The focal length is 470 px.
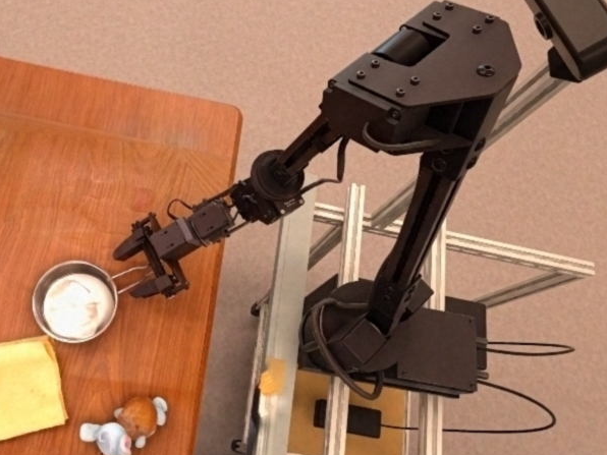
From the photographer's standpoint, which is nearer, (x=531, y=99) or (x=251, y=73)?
(x=531, y=99)

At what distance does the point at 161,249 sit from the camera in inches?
19.40

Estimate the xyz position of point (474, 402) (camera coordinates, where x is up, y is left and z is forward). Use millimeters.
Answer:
(-477, -434, 1368)

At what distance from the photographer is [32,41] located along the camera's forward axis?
1348 millimetres

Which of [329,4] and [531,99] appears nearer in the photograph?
[531,99]

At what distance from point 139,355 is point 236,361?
0.686 meters

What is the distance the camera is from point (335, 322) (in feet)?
1.664

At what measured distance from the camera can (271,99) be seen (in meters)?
1.551

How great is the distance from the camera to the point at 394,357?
1.687 feet

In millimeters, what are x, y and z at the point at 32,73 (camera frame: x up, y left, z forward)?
(217, 382, 623)

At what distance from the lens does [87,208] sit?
57.4 cm

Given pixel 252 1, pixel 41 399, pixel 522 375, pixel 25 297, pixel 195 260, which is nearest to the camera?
pixel 41 399

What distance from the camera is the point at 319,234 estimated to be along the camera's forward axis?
1.415 meters

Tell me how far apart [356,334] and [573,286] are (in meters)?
1.386

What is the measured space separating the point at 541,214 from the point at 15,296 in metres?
1.602

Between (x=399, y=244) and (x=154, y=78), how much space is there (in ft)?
4.155

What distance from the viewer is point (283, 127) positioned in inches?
59.94
